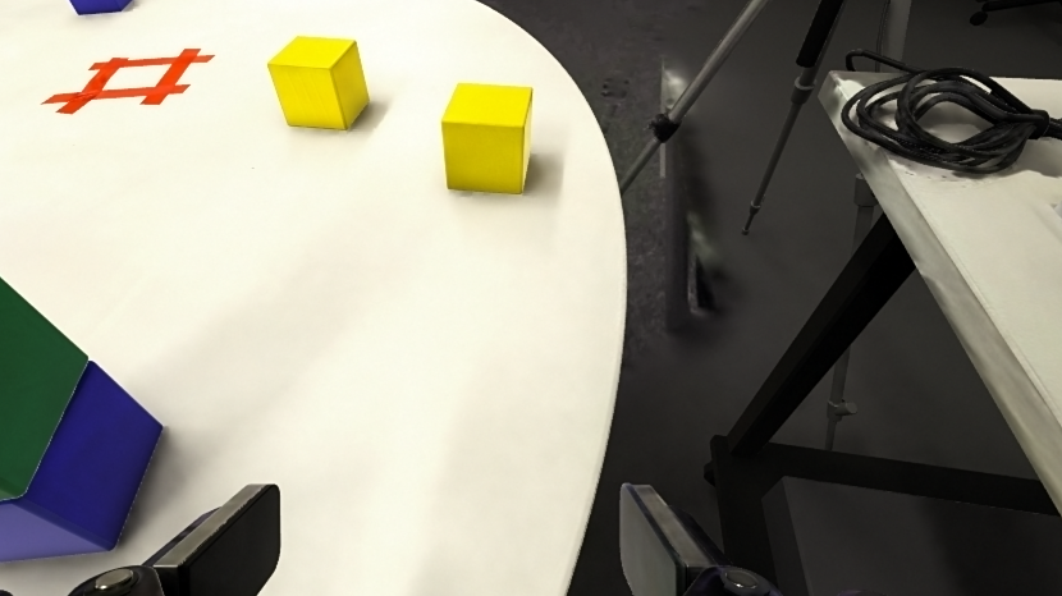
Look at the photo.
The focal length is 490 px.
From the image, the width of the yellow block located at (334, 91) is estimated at 0.067 m.
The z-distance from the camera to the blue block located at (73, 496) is 0.163 m.
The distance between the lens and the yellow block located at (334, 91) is 0.354 m.
